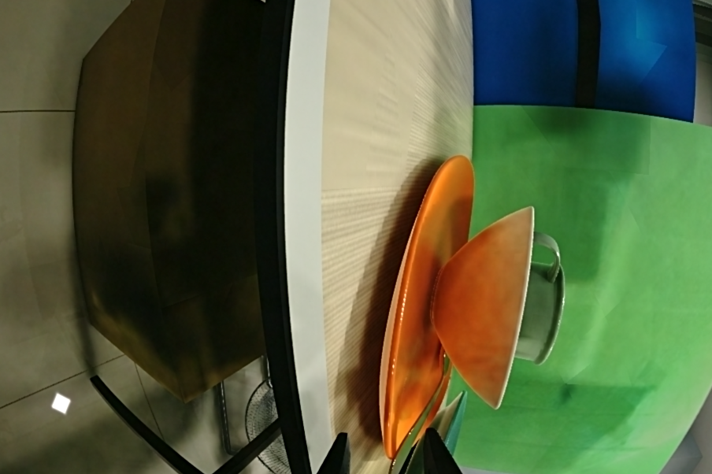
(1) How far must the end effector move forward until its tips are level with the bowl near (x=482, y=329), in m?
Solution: 0.086m.
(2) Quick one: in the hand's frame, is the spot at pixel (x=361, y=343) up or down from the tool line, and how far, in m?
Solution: 0.010m up.
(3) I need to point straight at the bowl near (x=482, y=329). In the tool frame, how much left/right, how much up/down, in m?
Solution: 0.060m to the right and 0.015m down.
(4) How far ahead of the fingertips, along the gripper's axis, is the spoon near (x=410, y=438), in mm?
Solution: 44mm.
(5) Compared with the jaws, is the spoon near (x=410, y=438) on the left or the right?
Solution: Right.
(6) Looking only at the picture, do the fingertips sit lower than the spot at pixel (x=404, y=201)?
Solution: Yes.
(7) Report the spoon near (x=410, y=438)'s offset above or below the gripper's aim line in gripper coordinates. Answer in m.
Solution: 0.068m down.
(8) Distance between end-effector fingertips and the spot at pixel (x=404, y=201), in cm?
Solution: 11.8cm.
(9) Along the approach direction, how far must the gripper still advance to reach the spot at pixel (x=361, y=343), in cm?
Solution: 4.5cm.
